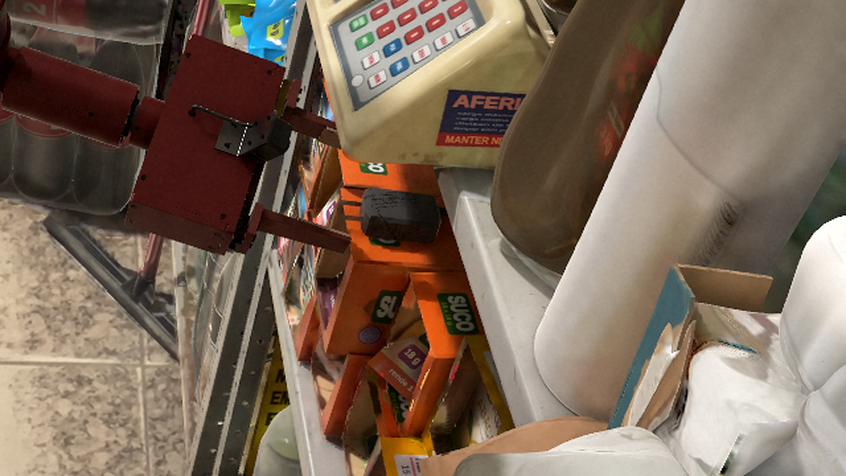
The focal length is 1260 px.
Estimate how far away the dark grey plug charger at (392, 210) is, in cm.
108.4
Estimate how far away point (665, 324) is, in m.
0.53
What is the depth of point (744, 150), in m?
0.53
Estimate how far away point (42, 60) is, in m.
0.86
